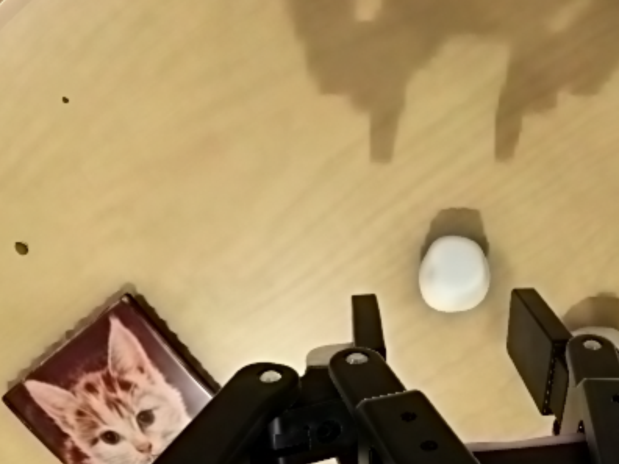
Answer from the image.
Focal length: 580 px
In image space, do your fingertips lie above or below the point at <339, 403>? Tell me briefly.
In the picture, the fingertips are above the point at <339, 403>.
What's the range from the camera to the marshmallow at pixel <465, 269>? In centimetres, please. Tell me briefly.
Depth: 21.6 cm.
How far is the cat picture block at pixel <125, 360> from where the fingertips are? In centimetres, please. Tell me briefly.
It's 14.8 cm.
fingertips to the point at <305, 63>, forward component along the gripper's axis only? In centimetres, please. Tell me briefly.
7.0 cm forward.
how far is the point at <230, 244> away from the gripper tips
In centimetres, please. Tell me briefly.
roughly 10.3 cm
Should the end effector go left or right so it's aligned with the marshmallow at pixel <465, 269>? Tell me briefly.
Right, I think.
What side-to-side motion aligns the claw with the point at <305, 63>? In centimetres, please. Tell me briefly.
Probably 4.3 cm to the left.
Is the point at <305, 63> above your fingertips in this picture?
Yes.
